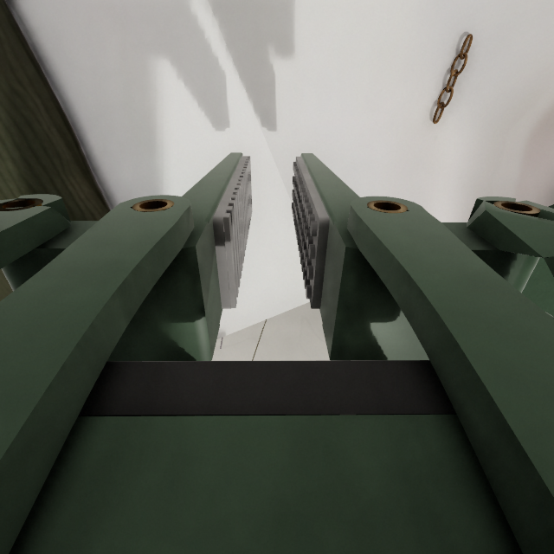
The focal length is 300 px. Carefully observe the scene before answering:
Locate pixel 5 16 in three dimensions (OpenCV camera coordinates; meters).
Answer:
(-0.123, -0.118, 0.137)

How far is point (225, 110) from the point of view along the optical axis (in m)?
0.157

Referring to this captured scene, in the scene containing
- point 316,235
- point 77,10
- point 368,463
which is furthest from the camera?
point 77,10

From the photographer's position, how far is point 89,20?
141 millimetres

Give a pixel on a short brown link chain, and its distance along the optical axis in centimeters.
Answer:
[464,55], 14.8 centimeters

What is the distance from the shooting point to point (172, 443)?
1.9 cm

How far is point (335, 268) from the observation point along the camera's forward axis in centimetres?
5.2

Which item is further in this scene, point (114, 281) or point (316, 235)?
point (316, 235)

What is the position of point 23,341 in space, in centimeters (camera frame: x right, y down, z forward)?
(-1.7, 0.4, 2.1)

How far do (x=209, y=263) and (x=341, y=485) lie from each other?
4.3 centimetres

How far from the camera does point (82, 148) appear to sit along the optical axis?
0.162 meters

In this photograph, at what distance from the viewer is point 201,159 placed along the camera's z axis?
0.543ft

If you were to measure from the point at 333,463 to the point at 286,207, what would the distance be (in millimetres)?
167

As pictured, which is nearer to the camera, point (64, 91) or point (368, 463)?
point (368, 463)

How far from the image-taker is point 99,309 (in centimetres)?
2.4

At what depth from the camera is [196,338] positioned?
5.2 cm

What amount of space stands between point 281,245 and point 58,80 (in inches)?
5.54

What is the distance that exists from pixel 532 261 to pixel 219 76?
0.523 feet
